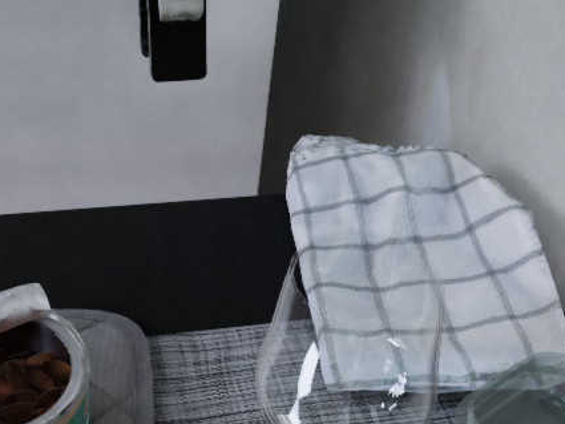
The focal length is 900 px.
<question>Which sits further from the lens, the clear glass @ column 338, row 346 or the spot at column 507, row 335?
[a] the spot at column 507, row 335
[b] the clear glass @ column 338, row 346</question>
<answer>a</answer>
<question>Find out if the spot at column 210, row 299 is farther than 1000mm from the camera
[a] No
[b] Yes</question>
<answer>a</answer>
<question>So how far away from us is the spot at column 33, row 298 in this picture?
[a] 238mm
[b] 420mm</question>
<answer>b</answer>
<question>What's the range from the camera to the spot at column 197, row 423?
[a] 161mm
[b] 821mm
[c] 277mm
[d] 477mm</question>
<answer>d</answer>
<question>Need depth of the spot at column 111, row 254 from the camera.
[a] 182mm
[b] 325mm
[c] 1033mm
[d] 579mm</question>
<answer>d</answer>
